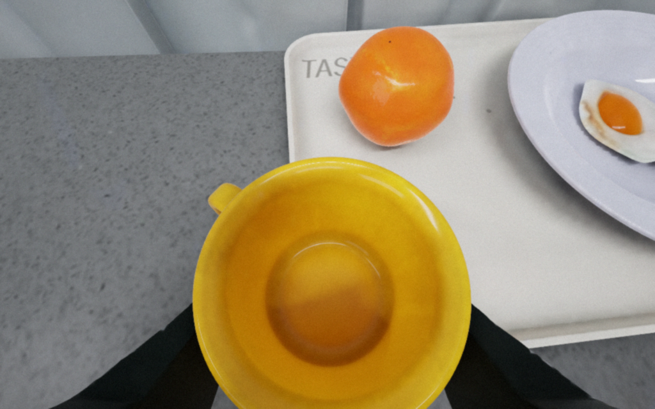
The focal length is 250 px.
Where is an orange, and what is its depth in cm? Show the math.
Pixel: (384, 84)
Edge pixels: (359, 47), (438, 125)
Span in pixels = √((438 − 359)² + (125 − 47)²) = 111 px
Real span ≈ 7.0 cm
Distance = focal length × real span / span in pixels = 250 × 7.0 / 111 = 15.8 cm
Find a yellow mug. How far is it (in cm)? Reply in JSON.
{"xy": [327, 277], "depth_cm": 13.5}
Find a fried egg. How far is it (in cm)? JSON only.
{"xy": [617, 117], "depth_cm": 19.6}
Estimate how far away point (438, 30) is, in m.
0.244
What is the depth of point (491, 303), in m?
0.155
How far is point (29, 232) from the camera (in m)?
0.176
